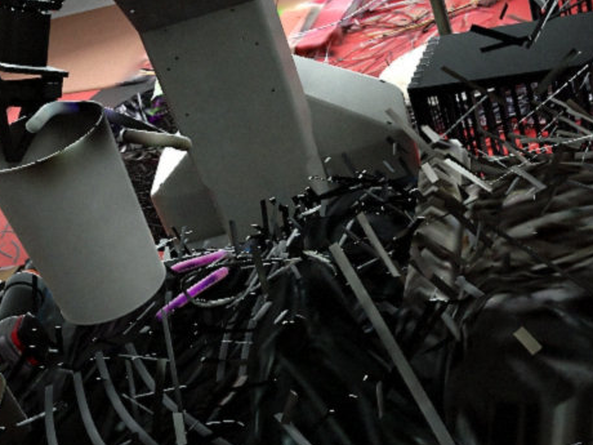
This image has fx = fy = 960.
**Question:** Looking at this photo, what's the depth of point 74,178?
[A] 1688 mm
[B] 911 mm
**Answer:** [B]

**Question:** Which is further into the scene, point 248,85 or the grey cylindrical container near 92,187?
[A] the grey cylindrical container near 92,187
[B] point 248,85
**Answer:** [B]

**Question:** what is distance of point 89,200 to the camera
[A] 3095 mm
[B] 927 mm
[C] 2071 mm
[D] 1386 mm
**Answer:** [B]

**Question:** How far away from the viewer does point 129,336 sit?
[A] 359 mm
[B] 622 mm
[C] 1080 mm
**Answer:** [C]

**Question:** Along the viewing direction, how far away is point 589,23?
[A] 1432 mm
[B] 658 mm
[C] 3116 mm
**Answer:** [A]

**Question:** Which object lies further away from the lens, point 322,70 or point 111,316?
[A] point 111,316
[B] point 322,70
**Answer:** [B]

